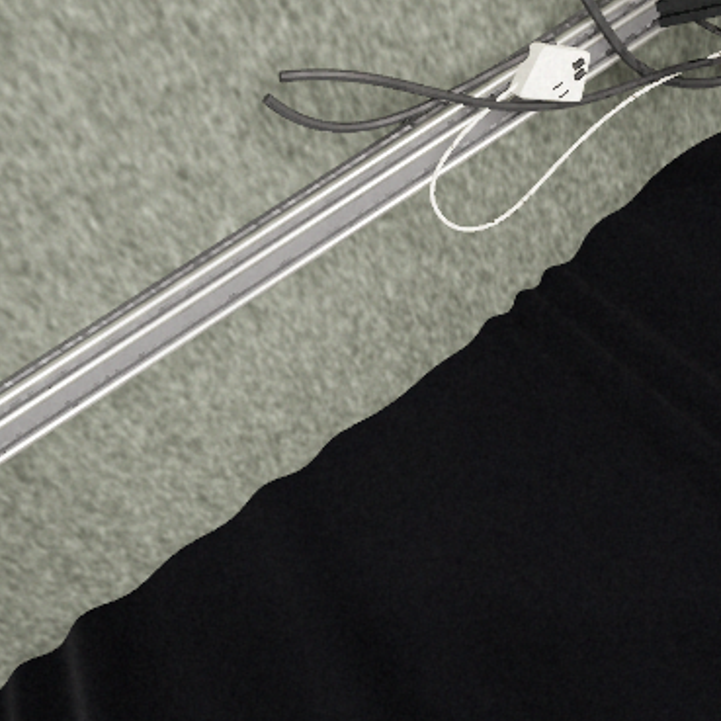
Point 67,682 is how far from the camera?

Approx. 1.38 m

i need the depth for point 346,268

Approx. 1.30 m

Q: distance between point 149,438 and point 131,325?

Approx. 0.21 m

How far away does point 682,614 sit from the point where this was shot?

Approx. 0.99 m

